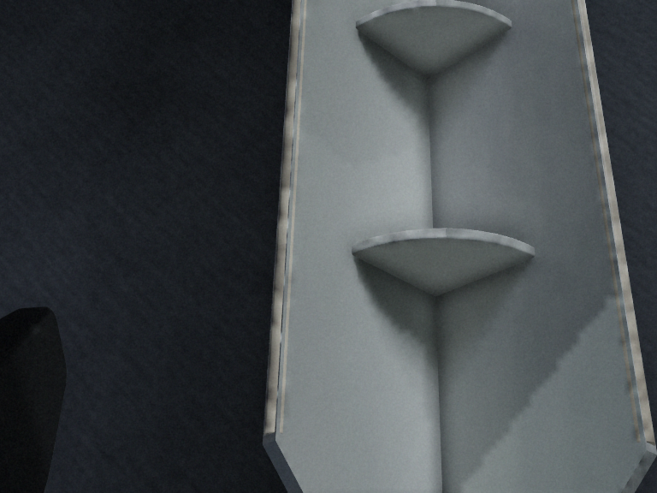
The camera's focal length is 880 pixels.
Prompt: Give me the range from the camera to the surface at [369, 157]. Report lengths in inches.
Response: 5.3

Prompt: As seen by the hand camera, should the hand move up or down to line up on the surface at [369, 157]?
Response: up

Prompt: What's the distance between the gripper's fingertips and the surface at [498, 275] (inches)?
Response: 0.9

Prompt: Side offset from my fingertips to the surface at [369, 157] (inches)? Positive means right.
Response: -0.1

